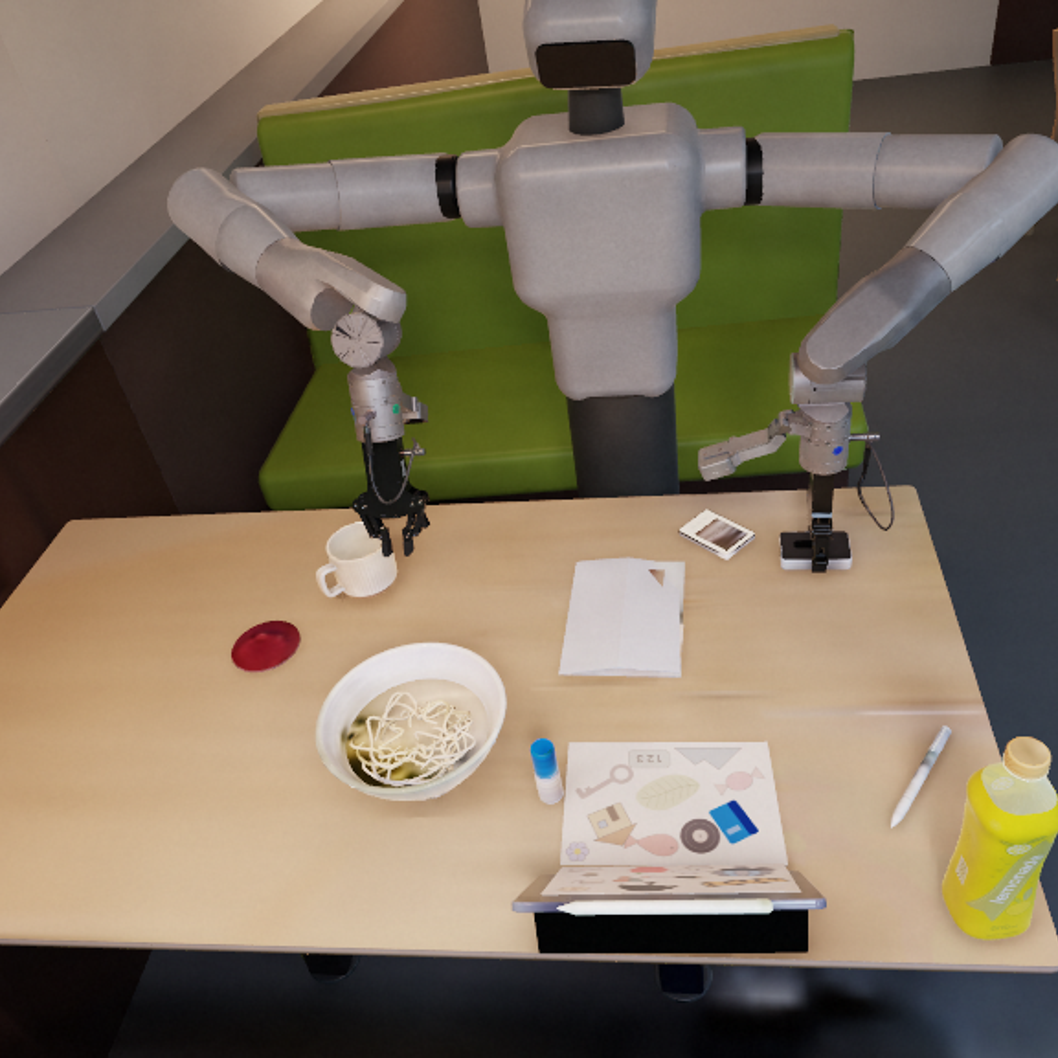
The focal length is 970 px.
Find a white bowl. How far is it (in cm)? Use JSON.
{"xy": [364, 731], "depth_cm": 106.8}
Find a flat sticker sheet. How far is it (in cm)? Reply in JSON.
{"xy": [680, 781], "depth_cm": 103.6}
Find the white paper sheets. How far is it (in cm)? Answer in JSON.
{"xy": [614, 625], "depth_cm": 121.7}
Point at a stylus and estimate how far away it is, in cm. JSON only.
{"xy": [662, 904], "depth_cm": 77.0}
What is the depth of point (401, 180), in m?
1.281
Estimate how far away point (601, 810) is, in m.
1.021
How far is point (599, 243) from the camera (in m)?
1.265
